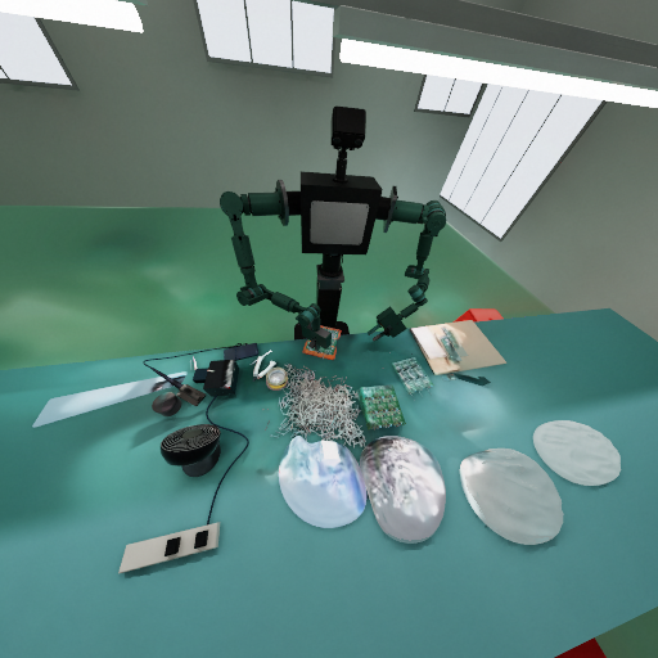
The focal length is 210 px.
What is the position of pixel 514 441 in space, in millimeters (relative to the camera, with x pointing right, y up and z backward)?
(846, -512, -950)

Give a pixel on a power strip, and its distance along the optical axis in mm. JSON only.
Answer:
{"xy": [176, 541], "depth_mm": 633}

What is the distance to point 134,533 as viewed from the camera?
0.670 metres

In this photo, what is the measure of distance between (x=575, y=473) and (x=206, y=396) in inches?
63.32

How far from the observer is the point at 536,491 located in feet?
2.550

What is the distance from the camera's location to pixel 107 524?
0.677m

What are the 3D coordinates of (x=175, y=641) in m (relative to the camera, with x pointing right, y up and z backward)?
(-0.407, -0.829, -0.553)

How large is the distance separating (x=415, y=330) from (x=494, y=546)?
94.8cm

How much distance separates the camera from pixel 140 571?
2.043ft

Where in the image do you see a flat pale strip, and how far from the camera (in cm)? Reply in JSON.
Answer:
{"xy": [66, 405], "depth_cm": 88.7}

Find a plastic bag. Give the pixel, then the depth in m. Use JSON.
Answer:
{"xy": [306, 477], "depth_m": 0.782}

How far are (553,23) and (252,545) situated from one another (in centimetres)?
149.2

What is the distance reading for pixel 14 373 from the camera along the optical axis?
956 millimetres

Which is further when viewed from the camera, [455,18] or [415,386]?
[415,386]

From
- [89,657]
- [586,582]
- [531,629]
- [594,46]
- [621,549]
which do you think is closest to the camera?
[594,46]

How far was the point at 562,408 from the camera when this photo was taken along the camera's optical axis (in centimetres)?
107.5

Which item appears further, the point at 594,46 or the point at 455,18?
the point at 594,46

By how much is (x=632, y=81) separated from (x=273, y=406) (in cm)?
142.9

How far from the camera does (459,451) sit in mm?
904

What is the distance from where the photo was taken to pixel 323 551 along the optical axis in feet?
2.229
